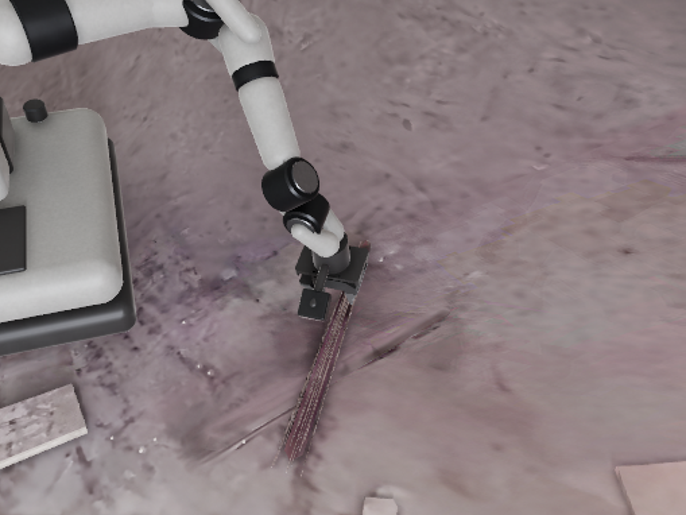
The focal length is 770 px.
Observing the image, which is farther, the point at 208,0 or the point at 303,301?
the point at 303,301

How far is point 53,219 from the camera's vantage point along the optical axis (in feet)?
4.164

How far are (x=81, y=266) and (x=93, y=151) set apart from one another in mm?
287

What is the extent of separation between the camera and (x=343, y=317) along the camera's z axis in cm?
135.9

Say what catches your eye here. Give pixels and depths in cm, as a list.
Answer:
- long dark grooved strip (314,384): 126.9 cm

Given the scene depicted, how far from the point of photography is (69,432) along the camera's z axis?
119.5 cm

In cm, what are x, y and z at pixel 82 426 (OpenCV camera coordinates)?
(-40.6, 26.4, 120.2)

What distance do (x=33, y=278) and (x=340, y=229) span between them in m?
0.482

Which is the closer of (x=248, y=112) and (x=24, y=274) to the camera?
(x=248, y=112)

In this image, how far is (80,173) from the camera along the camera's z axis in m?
1.349

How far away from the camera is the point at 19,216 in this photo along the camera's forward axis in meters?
1.262

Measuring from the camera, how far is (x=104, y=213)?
1.295m

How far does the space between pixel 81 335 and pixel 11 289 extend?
0.461 feet

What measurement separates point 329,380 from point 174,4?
63.0 cm

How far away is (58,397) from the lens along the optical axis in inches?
48.69

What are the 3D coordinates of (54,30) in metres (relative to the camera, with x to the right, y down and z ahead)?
(-0.363, -0.286, 0.964)

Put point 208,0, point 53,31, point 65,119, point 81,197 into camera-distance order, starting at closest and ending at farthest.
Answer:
1. point 53,31
2. point 208,0
3. point 81,197
4. point 65,119

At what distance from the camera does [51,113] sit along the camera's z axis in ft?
4.810
